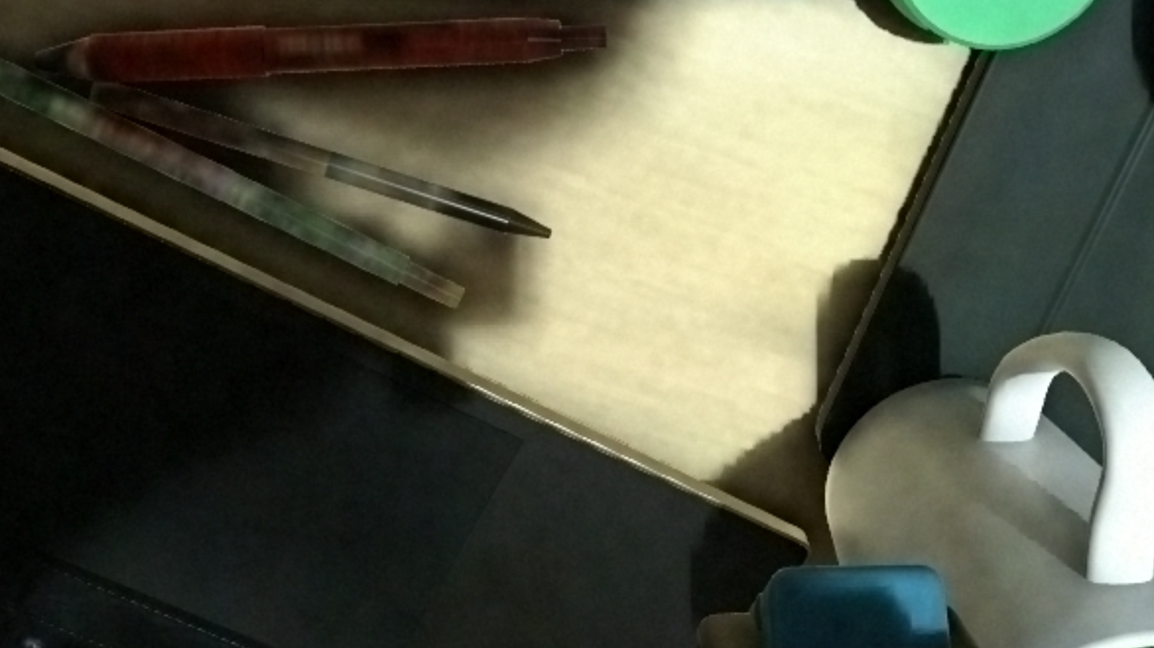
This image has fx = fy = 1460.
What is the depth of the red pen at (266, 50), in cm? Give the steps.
Actual size ≈ 15.2 cm
Endpoints: (35, 62), (606, 34)
Size in the image = √((606 - 35)² + (62 - 34)²) = 572 px
Distance from the camera = focal length · actual size / size in the image = 1460 · 15.2 / 572 = 38.8 cm
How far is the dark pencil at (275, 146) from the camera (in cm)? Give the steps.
Actual size ≈ 13.1 cm
Endpoints: (90, 89), (551, 233)
Size in the image = √((551 - 90)² + (233 - 89)²) = 483 px
Distance from the camera = focal length · actual size / size in the image = 1460 · 13.1 / 483 = 39.6 cm
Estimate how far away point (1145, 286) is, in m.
0.42
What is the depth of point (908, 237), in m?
0.42
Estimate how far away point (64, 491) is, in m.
0.43
